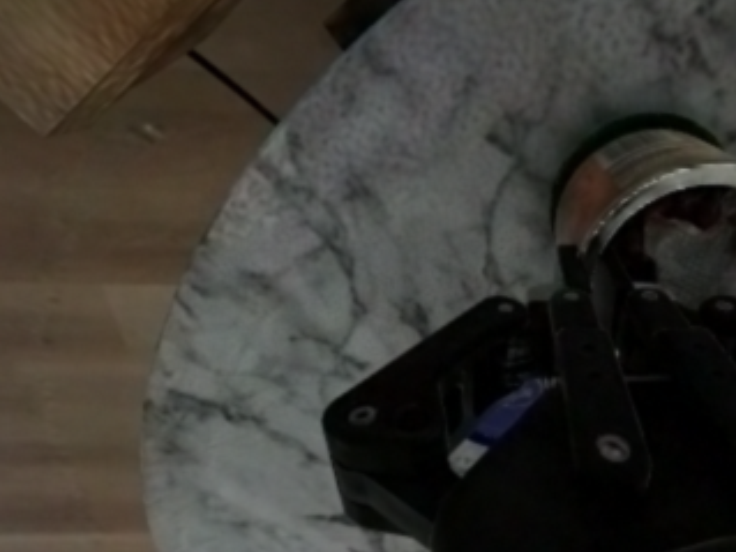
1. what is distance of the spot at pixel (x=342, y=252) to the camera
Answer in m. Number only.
0.251
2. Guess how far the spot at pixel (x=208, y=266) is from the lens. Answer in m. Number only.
0.274
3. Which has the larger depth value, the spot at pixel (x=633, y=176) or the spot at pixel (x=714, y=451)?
spot at pixel (x=633, y=176)
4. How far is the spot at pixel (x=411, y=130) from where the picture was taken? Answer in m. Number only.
0.214
